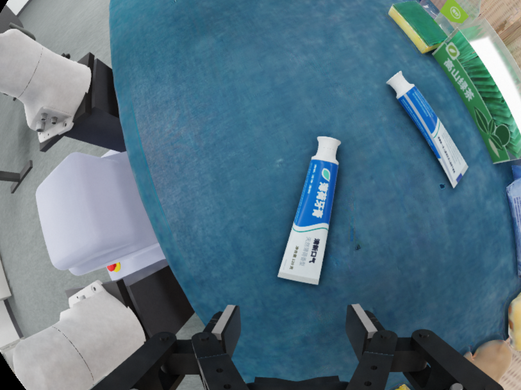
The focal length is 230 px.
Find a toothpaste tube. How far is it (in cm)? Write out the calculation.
Location: (315, 202)
Edges: (297, 281), (325, 136)
Size in the image = sqrt((325 - 297)^2 + (281 - 136)^2) = 148 px
Actual size: about 20.1 cm
Distance = focal length * actual size / size in the image = 230 * 20.1 / 148 = 31.2 cm
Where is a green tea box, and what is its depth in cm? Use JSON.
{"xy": [465, 48], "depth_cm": 25.3}
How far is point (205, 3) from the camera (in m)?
0.346
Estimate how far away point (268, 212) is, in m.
0.318
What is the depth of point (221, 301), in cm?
31.0
